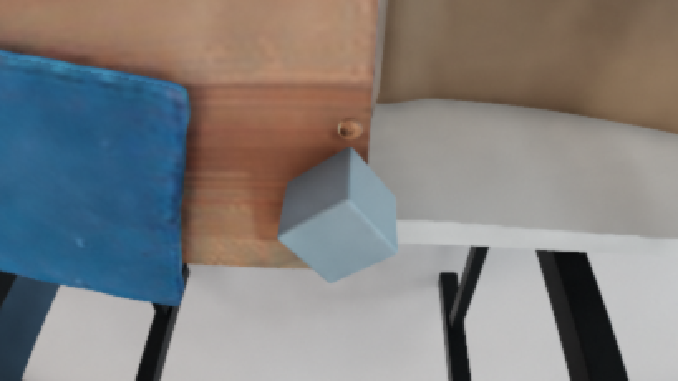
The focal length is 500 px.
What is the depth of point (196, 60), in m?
0.116
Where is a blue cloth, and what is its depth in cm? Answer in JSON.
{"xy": [60, 144], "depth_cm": 12.7}
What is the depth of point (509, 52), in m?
0.219
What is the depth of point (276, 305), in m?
1.081
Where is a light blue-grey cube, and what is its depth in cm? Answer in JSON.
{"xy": [347, 214], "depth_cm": 12.4}
